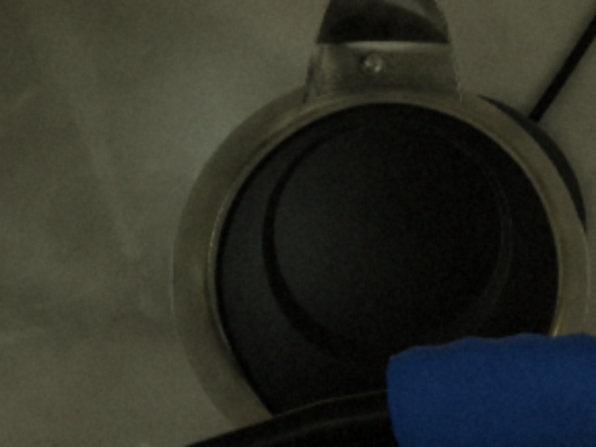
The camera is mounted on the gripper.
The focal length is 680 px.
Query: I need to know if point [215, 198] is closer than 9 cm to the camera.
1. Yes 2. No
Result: 2. No
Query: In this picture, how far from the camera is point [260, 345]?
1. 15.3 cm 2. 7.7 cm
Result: 1. 15.3 cm
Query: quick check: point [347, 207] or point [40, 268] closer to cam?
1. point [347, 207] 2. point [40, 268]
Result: 1. point [347, 207]
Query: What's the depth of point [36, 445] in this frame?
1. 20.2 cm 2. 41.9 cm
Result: 2. 41.9 cm
